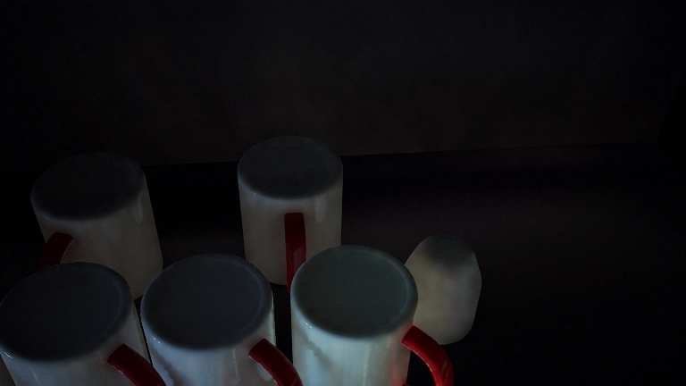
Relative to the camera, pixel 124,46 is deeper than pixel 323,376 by 0.151 meters.
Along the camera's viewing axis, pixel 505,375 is 0.504 meters out.
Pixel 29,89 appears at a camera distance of 0.609 meters.
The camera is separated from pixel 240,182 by 0.521 meters.
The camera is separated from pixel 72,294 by 0.433 meters.
